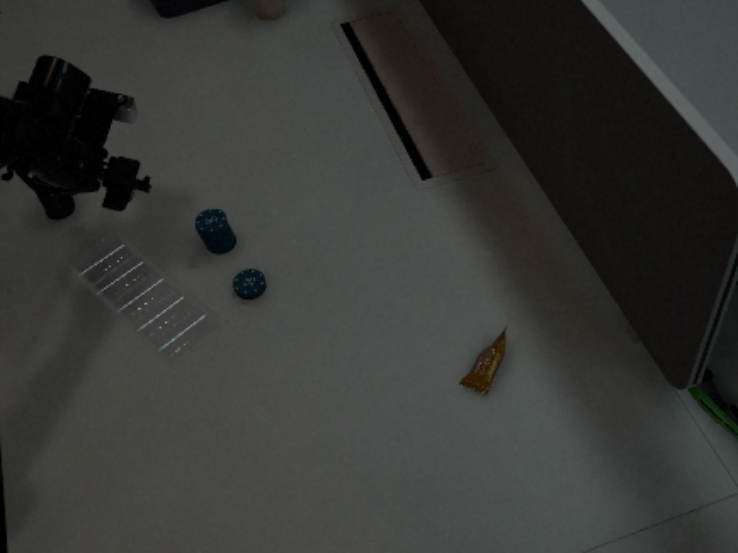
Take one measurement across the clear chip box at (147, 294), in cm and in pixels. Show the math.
Actual span ≈ 7.9 cm
Endpoints: (122, 321), (168, 272)
Span in pixels = √((168 − 122)² + (321 − 272)²) = 67 px
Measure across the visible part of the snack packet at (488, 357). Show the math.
Actual span ≈ 7.3 cm
Endpoints: (473, 389), (501, 331)
Span in pixels = √((501 − 473)² + (389 − 331)²) = 64 px
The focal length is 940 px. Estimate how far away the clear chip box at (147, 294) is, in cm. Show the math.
Distance = focal length × actual span ÷ span in pixels = 940 × 7.9 ÷ 67 = 110.8 cm
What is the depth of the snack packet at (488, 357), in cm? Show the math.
Distance = focal length × actual span ÷ span in pixels = 940 × 7.3 ÷ 64 = 107.2 cm
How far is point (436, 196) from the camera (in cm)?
124.3
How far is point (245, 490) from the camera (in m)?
0.965
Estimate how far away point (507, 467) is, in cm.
97.2
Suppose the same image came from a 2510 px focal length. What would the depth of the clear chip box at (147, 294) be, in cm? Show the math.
Distance = focal length × actual span ÷ span in pixels = 2510 × 7.9 ÷ 67 = 296.0 cm
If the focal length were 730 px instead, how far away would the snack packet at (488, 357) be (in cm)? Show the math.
Distance = focal length × actual span ÷ span in pixels = 730 × 7.3 ÷ 64 = 83.3 cm
